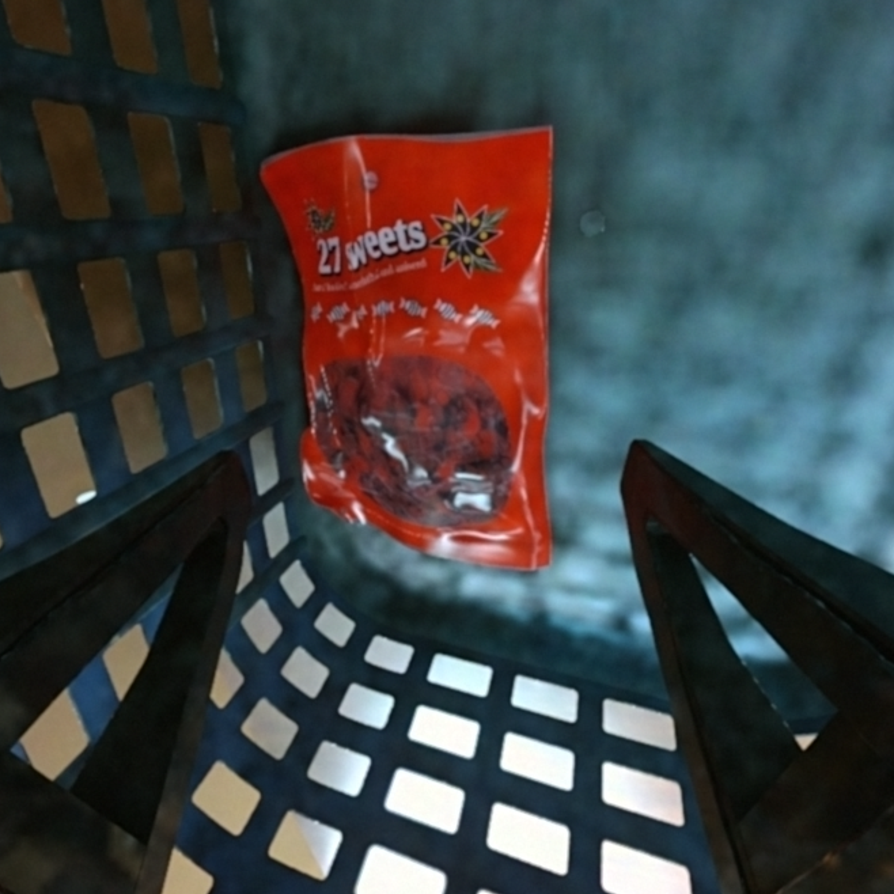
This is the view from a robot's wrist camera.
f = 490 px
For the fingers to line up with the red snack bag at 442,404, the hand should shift 4 mm to the right.
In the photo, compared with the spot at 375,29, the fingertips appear lower.
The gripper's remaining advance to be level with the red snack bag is 68 mm.
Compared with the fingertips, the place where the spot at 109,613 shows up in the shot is lower.
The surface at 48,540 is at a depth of 124 mm.
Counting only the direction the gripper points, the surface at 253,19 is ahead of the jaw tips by 125 mm.
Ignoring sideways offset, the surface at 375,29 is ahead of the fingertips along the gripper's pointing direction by 117 mm.
